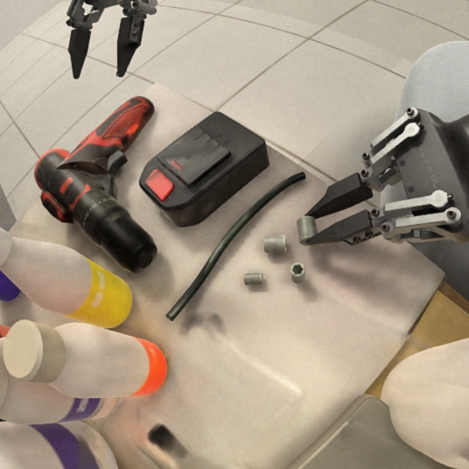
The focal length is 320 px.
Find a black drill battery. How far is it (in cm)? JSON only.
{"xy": [193, 163], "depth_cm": 27.0}
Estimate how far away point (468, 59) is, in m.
0.37
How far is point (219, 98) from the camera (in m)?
0.78
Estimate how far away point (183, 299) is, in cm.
25.8
